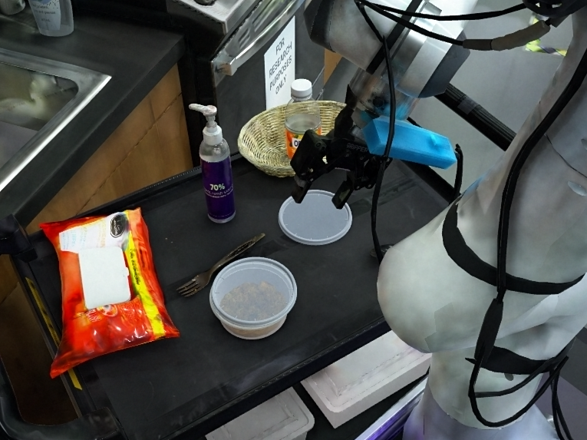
From the purple pump bottle at pixel 212,180 to the basket at pixel 281,157 it is 20.4 centimeters.
From pixel 438,239 to pixel 470,169 it is 196.9 centimeters.
From pixel 521,367 to pixel 117,89 it is 94.8 centimeters.
From pixel 249,226 to pixel 436,377 it is 48.5 centimeters.
